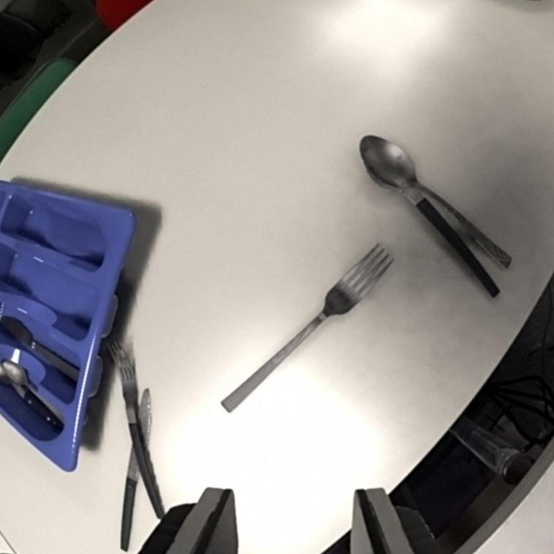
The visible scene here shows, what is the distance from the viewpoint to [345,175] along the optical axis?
0.31 metres

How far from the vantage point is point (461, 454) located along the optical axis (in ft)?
1.95

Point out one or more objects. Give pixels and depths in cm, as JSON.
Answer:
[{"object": "spoon", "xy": [479, 268], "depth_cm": 26.1}, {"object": "blue cutlery tray", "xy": [23, 270], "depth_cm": 37.1}, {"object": "fork", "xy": [338, 300], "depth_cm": 28.4}]

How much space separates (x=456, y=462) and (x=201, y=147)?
0.78 m

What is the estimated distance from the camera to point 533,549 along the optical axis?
0.585 ft

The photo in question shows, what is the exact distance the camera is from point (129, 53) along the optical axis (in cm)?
41.6

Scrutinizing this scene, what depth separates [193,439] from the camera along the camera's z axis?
287 mm

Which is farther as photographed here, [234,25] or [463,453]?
[463,453]

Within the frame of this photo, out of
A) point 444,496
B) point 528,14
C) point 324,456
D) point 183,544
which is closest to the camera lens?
point 183,544

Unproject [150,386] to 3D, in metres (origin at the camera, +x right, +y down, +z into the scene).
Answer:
(-0.128, 0.108, 0.305)

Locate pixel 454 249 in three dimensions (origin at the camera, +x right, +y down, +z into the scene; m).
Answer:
(0.158, -0.026, 0.270)

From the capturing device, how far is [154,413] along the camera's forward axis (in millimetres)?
299

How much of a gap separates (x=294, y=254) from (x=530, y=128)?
0.31 metres

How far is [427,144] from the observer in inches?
11.72

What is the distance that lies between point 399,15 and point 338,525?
60.8 cm

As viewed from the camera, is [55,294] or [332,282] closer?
[332,282]

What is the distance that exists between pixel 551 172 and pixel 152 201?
1.447ft

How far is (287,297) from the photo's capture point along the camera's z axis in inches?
11.64
